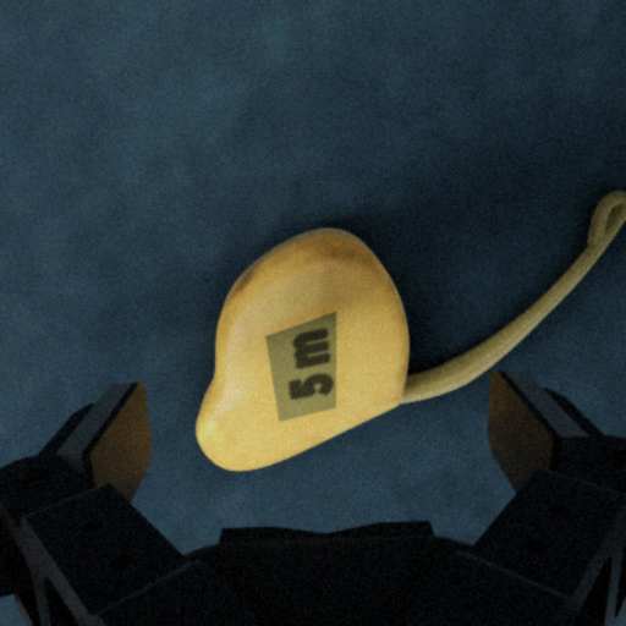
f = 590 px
Where along the depth axis is pixel (404, 446), counting from the camera? Tell me briefly.

About 25.4 cm from the camera.

What is the distance between the camera and the yellow tape measure at (302, 377)? Tell me briefly.

It's roughly 20.5 cm from the lens.

Pick the nearer of pixel (136, 430) and pixel (281, 91). Tell me briefly.

The closer one is pixel (136, 430).

